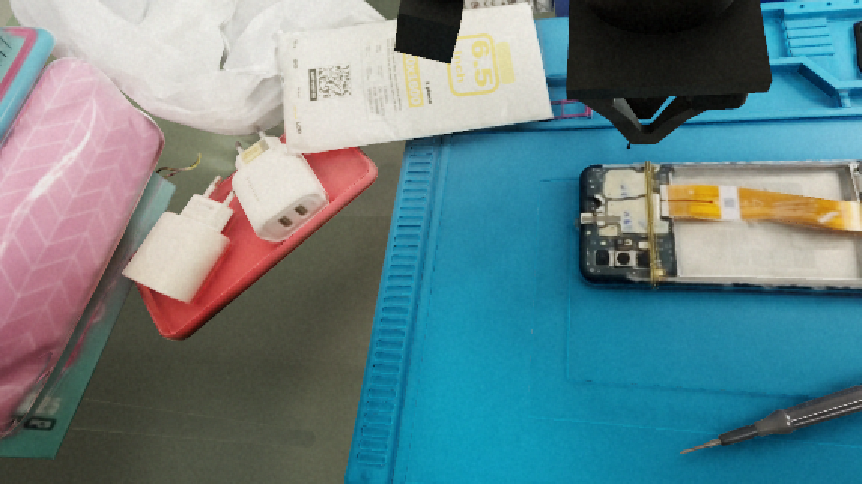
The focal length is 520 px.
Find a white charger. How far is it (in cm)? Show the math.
Pixel: (286, 199)
Edges: (240, 203), (306, 161)
Size in the image = sqrt((306 - 240)**2 + (203 - 161)**2) = 78 px
True size ~ 4.9 cm
Depth = focal length * true size / size in the image = 520 * 4.9 / 78 = 32.7 cm
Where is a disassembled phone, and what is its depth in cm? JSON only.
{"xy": [725, 226], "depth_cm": 28.8}
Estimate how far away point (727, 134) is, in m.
0.316
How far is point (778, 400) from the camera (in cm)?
24.9
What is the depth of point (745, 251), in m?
0.280
